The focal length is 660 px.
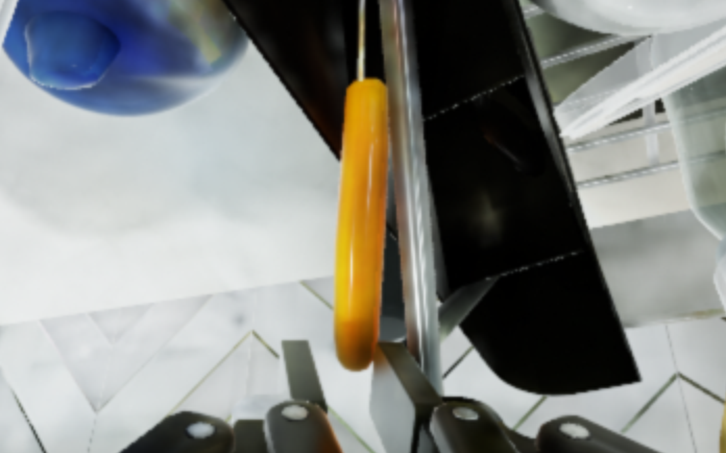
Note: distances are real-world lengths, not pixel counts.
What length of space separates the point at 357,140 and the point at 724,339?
36.0cm

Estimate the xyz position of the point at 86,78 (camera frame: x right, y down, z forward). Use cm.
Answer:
(-7.2, -3.8, 16.2)

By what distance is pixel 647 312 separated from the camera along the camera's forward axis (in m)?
0.34

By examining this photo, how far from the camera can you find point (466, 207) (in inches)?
10.31

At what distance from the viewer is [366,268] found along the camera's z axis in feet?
0.56

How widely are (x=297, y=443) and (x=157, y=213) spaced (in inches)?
15.90

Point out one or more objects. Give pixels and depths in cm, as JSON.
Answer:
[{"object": "silver rod", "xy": [420, 310], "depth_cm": 16.9}, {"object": "orange utensil", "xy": [351, 322], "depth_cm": 17.0}]

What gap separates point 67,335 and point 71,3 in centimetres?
52.8

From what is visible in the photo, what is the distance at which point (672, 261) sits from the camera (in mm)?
351

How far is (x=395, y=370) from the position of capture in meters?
0.15

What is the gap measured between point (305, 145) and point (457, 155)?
0.17 m

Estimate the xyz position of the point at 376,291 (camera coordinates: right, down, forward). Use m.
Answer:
(0.002, 0.017, 0.172)

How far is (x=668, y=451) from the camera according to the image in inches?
16.21

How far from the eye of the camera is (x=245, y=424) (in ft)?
0.41

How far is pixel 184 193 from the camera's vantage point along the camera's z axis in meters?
0.46
